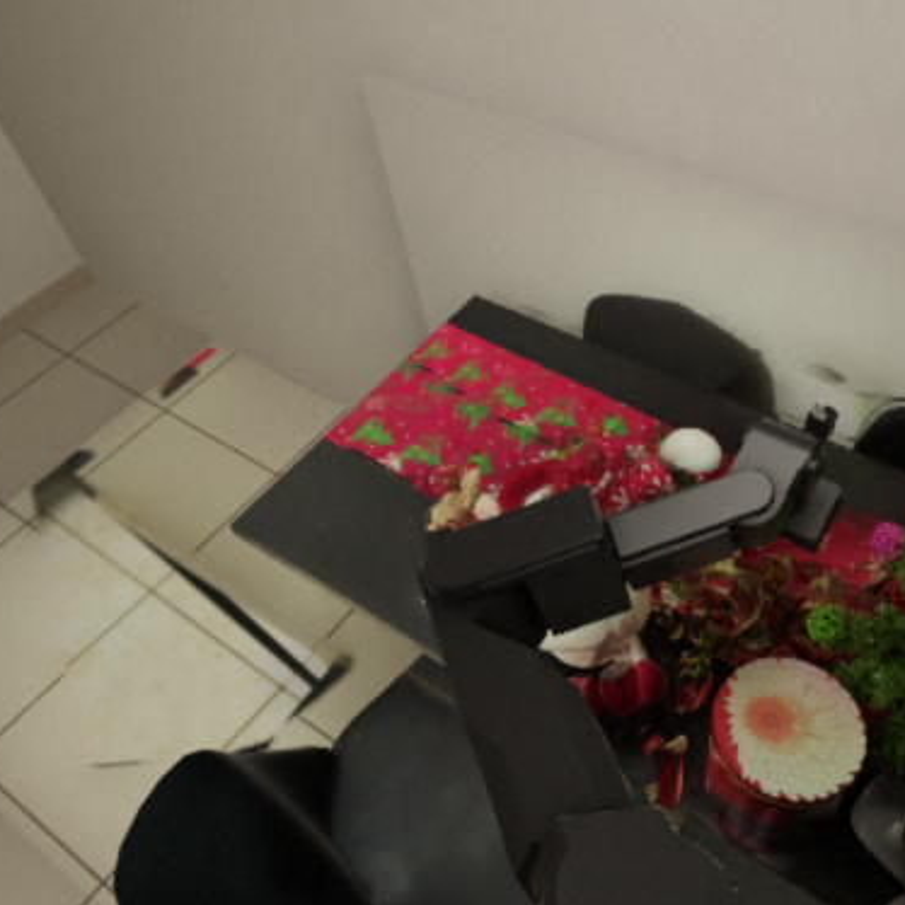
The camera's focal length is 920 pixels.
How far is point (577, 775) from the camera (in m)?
0.627
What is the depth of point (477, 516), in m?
1.268
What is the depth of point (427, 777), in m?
1.450
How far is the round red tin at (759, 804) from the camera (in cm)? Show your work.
Real size: about 14.7 cm
Endpoints: (704, 780), (825, 834)
Apparent size = sqrt((825 - 704)^2 + (834 - 780)^2) = 133 px
Distance = focal length * real size / apparent size = 920 * 14.7 / 133 = 101.7 cm
